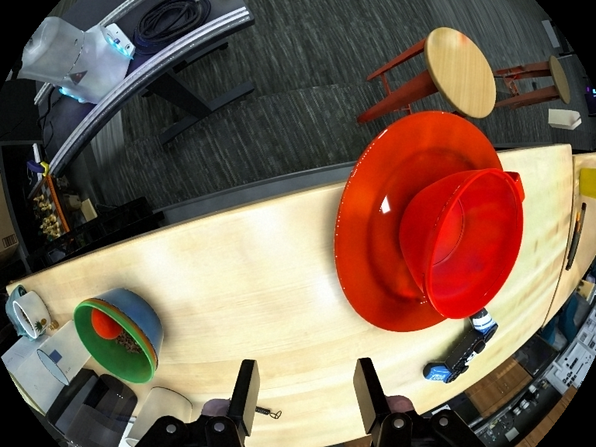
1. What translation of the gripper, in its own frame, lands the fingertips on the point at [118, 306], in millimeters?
left by 192 mm, down by 23 mm, forward by 62 mm
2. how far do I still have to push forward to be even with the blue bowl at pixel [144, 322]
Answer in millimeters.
75 mm
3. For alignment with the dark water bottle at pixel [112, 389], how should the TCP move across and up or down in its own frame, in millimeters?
left by 334 mm, down by 239 mm
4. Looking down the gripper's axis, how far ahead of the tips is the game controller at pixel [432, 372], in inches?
4.9 in
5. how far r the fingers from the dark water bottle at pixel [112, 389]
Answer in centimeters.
41.6 cm
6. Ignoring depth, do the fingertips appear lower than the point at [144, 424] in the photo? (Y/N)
N
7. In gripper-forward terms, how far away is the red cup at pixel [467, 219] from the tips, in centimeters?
12.9 cm
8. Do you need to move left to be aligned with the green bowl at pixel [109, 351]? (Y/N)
Y
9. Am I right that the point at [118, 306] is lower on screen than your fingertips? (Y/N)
N
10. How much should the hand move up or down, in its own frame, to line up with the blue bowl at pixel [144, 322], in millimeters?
down by 48 mm
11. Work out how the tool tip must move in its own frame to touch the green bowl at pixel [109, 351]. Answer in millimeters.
left by 256 mm, down by 110 mm, forward by 62 mm
